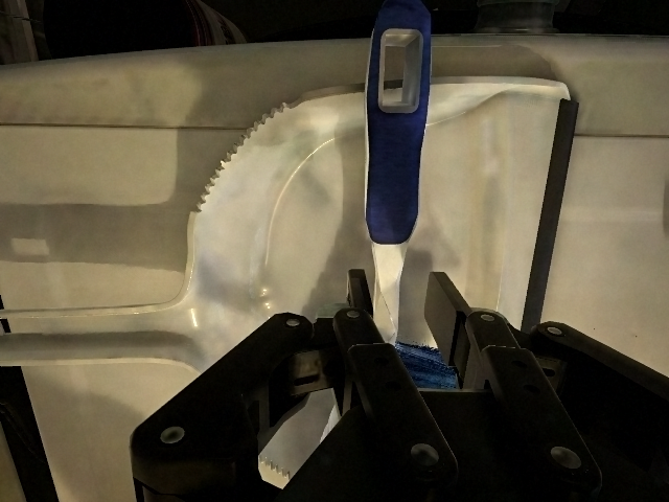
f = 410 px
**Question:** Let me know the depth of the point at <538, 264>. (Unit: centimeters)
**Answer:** 24.3 cm

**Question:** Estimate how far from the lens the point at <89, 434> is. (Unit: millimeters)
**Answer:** 313 mm

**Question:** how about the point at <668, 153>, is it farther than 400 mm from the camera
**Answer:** nope

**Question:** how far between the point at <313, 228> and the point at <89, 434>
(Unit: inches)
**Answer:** 9.5 in

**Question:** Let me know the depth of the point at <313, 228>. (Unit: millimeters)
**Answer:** 245 mm

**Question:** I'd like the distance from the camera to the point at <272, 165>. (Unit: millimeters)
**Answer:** 223 mm

